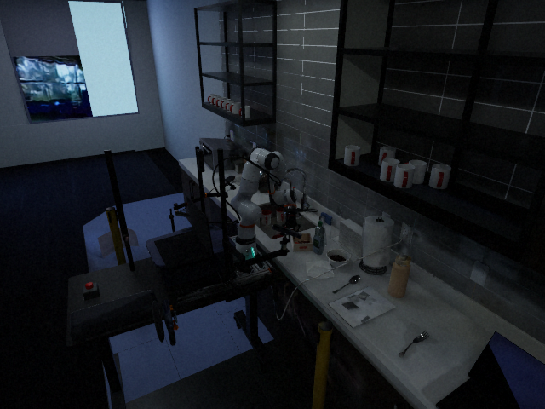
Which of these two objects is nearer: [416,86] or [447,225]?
[447,225]

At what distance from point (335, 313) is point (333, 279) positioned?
287mm

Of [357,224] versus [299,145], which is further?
[299,145]

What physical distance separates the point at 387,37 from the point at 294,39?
962 mm

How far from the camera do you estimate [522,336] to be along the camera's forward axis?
5.166 feet

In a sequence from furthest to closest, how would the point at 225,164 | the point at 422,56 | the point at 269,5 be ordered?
the point at 225,164 → the point at 269,5 → the point at 422,56

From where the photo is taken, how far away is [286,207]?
246.4 cm

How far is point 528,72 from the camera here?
4.451 feet

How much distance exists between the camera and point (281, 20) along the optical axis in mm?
2739

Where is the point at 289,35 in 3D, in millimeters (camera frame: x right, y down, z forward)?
(127, -1289, 2689)

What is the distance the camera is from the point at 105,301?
6.468 ft

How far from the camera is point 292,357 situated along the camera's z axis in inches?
95.46

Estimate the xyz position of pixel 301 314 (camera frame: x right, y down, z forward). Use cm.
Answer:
(17.6, 67.9, 217.2)

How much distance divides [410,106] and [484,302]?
3.450ft

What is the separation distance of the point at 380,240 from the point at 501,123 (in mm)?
854

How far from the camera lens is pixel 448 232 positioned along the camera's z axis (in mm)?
1815

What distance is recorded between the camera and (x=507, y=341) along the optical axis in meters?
1.468
